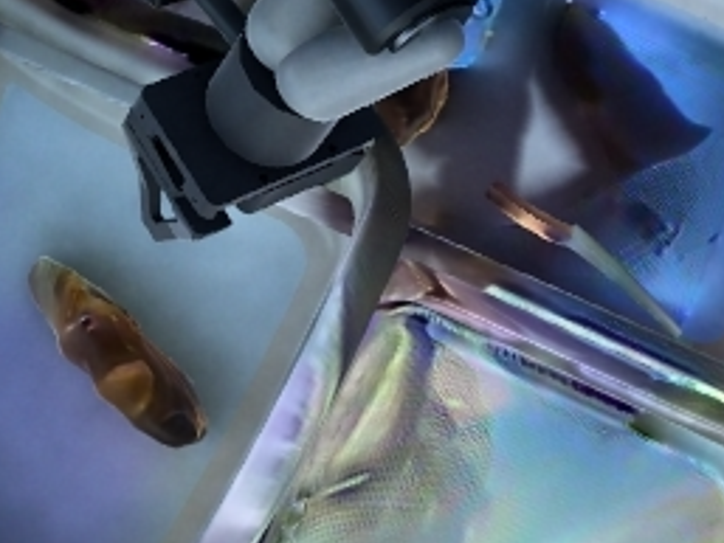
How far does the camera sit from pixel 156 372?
1.109m

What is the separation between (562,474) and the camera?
1.105 m

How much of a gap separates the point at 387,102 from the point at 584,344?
0.580 ft

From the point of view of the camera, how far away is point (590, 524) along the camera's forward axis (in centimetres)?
109.9

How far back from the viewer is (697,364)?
3.724 feet

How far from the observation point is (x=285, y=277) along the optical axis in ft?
3.887

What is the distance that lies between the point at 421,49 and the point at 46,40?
345 millimetres

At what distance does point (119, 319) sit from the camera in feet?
3.702

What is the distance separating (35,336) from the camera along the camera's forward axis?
1161mm

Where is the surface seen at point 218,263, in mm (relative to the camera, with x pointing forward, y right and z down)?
(1183, -80, -5)

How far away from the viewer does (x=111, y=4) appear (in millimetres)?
1113

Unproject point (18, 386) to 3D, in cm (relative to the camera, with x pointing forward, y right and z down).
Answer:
(115.1, -18.6, 6.3)

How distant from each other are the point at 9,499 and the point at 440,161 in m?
0.309

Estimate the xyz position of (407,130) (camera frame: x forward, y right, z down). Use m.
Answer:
(1.171, 0.025, -0.079)

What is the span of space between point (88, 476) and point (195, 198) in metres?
0.265

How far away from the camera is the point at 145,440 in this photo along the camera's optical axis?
3.773 ft
